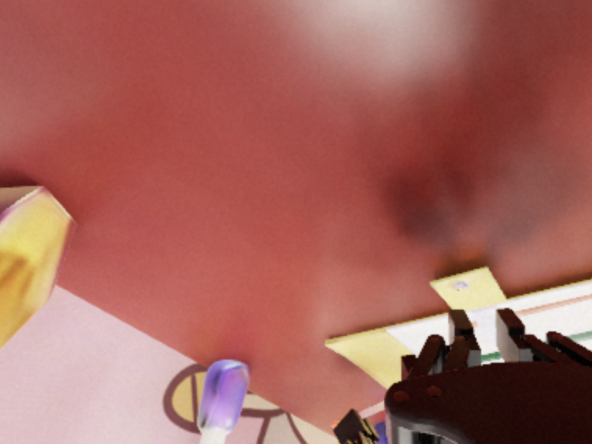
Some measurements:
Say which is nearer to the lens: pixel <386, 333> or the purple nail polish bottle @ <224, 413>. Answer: Should be pixel <386, 333>.
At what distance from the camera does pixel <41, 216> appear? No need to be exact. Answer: 19cm or so.
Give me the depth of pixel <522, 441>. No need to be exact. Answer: That's 10cm.
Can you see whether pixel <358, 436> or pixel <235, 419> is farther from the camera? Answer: That's pixel <235, 419>.
